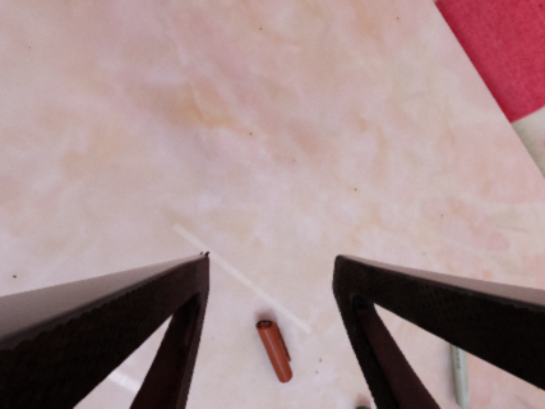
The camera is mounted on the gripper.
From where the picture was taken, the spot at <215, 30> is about 14.5cm away.
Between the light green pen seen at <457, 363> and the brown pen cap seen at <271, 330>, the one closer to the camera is the brown pen cap.
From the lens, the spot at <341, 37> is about 18.9cm away.
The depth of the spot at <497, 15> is 25.7cm.
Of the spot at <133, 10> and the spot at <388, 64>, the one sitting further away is the spot at <388, 64>.
